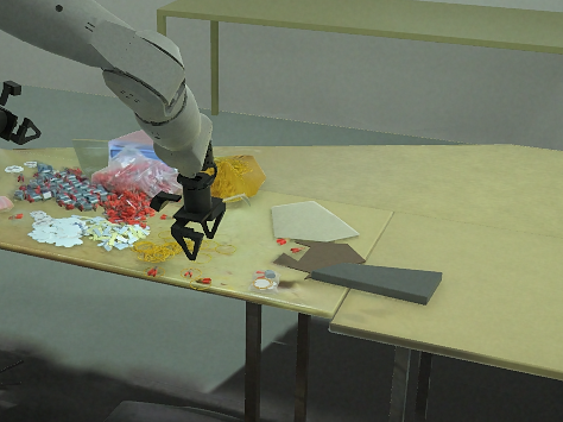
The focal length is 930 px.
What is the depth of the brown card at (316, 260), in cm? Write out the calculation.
Actual size: about 20.0 cm
Edge pixels: (275, 259), (365, 262)
Size in the image = sqrt((365 - 275)^2 + (262 - 259)^2) = 90 px
Distance = focal length * actual size / size in the image = 930 * 20.0 / 90 = 206.7 cm
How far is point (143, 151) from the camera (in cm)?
258.2
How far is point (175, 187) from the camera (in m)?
2.372
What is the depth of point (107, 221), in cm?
223.7
